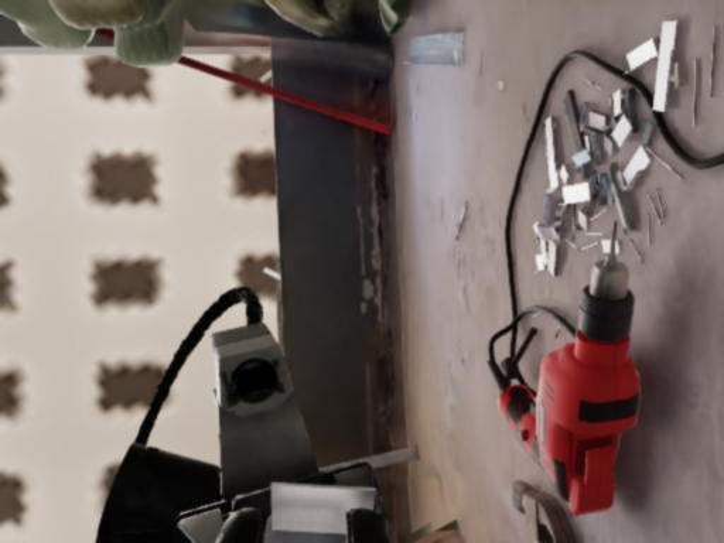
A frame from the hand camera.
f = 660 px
Is the metal offcut at <668, 54> nearer than 20 cm to the camera or not?
Answer: nope
Looking at this photo, what's the depth of the red power drill at <596, 416>?
Answer: roughly 52 cm
How much distance separates the camera from pixel <294, 422>?
Answer: roughly 33 cm
Is the metal scrap at <570, 113> or pixel <144, 539> the nearer one?
Answer: pixel <144, 539>
